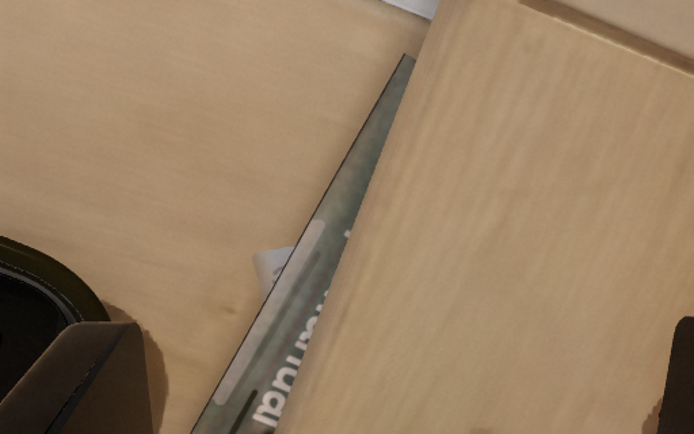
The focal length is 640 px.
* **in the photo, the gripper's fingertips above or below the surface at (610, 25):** below
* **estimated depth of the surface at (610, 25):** 165 mm
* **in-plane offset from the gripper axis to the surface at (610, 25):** 61 mm to the right / 39 mm up
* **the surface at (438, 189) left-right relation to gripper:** right
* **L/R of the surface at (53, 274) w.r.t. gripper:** left
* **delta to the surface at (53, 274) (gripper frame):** 82 mm to the left / 23 mm down / 85 mm forward
